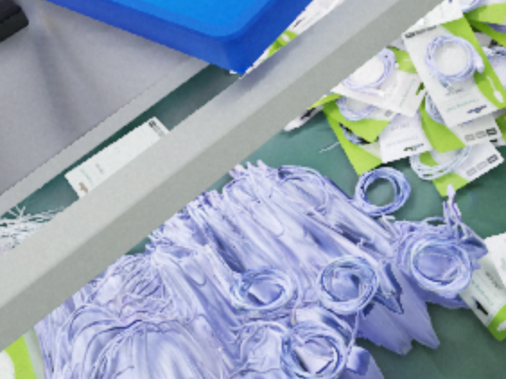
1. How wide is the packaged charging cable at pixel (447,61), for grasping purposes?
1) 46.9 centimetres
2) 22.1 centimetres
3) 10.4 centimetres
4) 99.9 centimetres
3
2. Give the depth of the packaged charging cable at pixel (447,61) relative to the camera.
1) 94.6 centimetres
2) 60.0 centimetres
1
